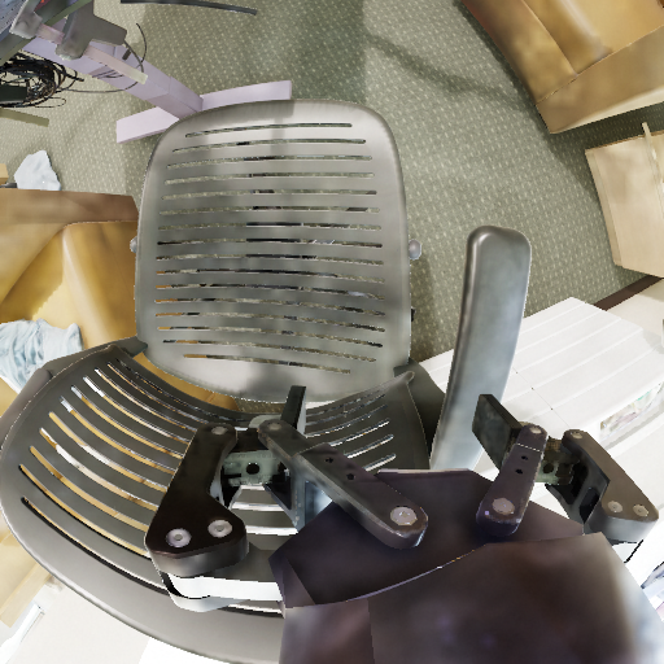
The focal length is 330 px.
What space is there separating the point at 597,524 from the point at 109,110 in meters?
1.47

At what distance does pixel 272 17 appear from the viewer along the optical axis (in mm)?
698

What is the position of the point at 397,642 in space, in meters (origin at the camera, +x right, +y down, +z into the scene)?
(0.008, 0.037, 0.026)

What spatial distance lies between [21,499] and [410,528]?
1.294 feet

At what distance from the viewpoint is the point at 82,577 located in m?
0.19

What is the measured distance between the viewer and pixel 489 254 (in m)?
0.22

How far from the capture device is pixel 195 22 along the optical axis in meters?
0.71

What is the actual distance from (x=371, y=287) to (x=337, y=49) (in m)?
0.82

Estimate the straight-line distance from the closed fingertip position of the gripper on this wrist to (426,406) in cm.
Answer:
19.1

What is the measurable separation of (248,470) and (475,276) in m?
0.20

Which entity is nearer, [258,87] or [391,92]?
[258,87]

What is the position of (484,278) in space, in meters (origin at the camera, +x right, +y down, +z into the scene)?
(0.113, -0.040, 0.223)

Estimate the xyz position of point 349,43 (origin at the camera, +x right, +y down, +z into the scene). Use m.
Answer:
(0.053, -0.876, 0.719)

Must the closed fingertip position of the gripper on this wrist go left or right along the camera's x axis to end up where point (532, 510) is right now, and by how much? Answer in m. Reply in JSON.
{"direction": "right", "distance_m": 0.025}

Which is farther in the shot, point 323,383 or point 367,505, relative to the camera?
point 323,383

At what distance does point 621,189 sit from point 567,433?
3.323 feet

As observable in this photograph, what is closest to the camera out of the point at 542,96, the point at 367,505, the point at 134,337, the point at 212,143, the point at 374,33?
the point at 367,505

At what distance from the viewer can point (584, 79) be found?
0.42m

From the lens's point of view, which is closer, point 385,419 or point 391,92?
point 385,419

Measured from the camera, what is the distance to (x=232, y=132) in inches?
16.69

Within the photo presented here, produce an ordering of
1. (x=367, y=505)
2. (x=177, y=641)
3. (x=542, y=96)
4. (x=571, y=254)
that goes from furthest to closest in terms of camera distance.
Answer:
1. (x=571, y=254)
2. (x=542, y=96)
3. (x=177, y=641)
4. (x=367, y=505)

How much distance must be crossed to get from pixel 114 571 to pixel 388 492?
322 millimetres

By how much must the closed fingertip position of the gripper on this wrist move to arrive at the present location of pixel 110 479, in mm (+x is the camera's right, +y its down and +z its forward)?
(-277, 129, 113)

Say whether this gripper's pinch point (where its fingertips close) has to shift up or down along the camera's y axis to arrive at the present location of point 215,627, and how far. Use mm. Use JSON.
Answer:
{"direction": "down", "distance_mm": 213}

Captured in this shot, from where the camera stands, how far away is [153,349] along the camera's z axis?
1.773 feet

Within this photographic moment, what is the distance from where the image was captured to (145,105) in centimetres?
81.4

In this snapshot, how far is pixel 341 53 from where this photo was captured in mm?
734
